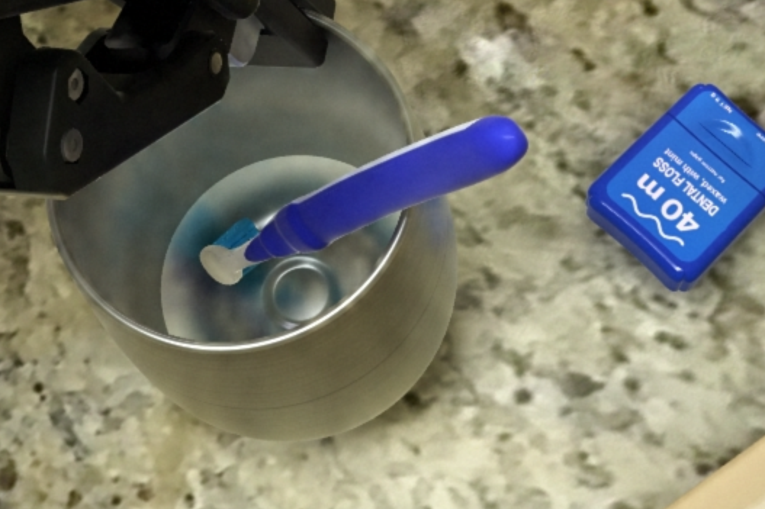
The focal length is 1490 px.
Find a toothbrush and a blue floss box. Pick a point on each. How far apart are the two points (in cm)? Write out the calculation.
Toothbrush: at (243, 247), depth ≈ 35.4 cm
Blue floss box: at (703, 212), depth ≈ 41.6 cm
Gap in the image plane ≈ 12.1 cm
Depth gap = 41.6 - 35.4 = 6.2 cm
Straight-line distance = sqrt(gap in the image plane^2 + depth gap^2) = sqrt(12.1^2 + 6.2^2) = 13.6 cm
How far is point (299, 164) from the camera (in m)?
0.400
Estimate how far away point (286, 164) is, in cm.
40.0
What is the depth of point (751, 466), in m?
0.273
